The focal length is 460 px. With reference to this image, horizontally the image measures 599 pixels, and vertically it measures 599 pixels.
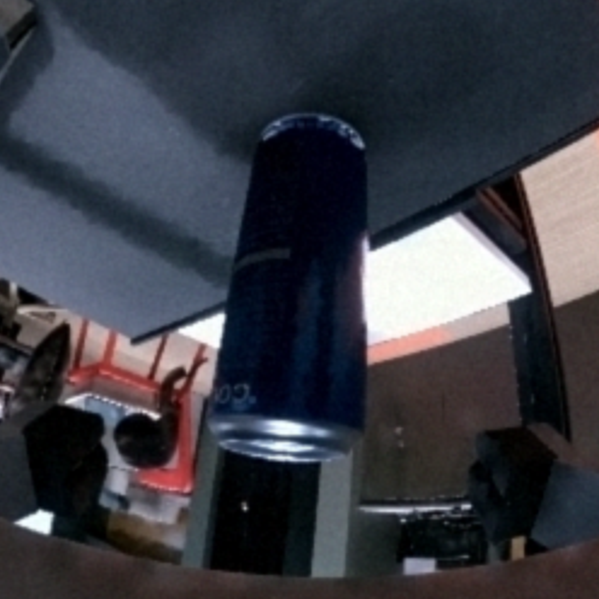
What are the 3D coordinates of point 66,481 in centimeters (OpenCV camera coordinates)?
(-4.1, 3.6, 7.4)

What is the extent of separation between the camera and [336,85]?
17.3 centimetres

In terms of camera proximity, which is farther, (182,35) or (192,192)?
(192,192)

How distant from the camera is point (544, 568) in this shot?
37 millimetres

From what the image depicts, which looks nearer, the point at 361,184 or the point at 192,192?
the point at 361,184

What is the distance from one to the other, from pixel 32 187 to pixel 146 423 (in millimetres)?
1690

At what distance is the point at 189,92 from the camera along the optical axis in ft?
0.59

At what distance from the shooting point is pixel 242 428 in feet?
0.44

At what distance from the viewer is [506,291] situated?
1.091 ft

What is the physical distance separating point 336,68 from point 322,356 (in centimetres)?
11.0

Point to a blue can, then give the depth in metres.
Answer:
(303,341), 0.141 metres

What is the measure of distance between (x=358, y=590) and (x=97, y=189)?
260 mm

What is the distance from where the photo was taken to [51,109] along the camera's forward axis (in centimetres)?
19.3

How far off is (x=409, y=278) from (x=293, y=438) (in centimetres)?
21.2

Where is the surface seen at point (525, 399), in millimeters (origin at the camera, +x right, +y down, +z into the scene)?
(162, 80, 310)

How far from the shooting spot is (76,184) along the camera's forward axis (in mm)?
246

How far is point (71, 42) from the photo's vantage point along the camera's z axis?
15.7 centimetres

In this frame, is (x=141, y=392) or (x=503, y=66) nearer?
(x=503, y=66)
